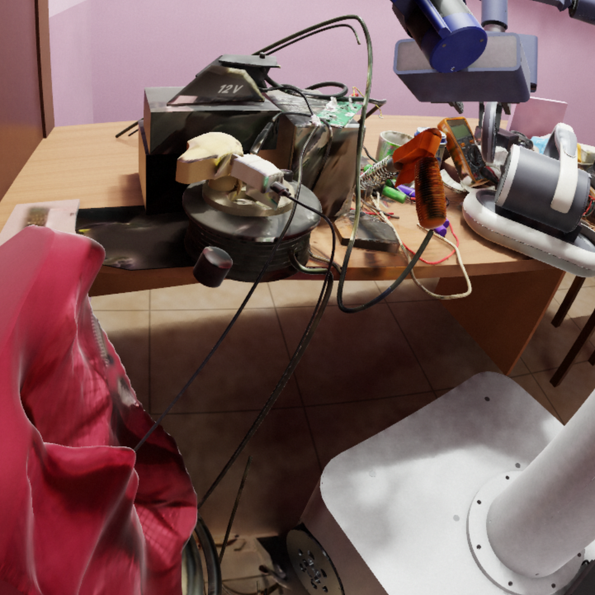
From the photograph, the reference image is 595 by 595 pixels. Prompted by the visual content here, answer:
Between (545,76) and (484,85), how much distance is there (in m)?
1.397

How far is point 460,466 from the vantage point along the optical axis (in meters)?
0.829

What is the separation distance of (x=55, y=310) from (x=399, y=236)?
49.6 centimetres

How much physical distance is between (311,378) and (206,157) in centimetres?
94.6

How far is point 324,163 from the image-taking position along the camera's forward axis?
637 mm

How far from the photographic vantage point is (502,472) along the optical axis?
2.713 ft

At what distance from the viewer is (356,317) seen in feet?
5.265

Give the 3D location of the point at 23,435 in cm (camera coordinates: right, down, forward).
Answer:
(-18.8, 10.3, 29.4)

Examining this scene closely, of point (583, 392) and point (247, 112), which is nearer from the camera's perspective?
point (247, 112)

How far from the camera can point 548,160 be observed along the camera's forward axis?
0.663 metres

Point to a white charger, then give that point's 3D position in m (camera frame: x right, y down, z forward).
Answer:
(266, 180), at (-0.030, -0.120, 0.487)

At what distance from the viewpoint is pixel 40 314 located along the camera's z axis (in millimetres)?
361

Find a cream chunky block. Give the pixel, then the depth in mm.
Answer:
[200,156], 517 mm

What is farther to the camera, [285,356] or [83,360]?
[285,356]

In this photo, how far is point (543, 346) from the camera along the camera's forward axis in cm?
162.8

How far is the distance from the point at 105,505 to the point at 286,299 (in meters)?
1.282

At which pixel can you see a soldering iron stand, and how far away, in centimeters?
[375,238], 65.8 centimeters

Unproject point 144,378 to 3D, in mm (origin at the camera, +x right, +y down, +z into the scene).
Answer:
(-407, 226, 1255)

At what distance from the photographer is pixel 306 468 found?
3.722 feet

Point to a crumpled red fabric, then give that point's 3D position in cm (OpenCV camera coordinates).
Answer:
(43, 569), at (-18.9, 22.7, 30.8)

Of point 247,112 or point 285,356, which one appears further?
point 285,356
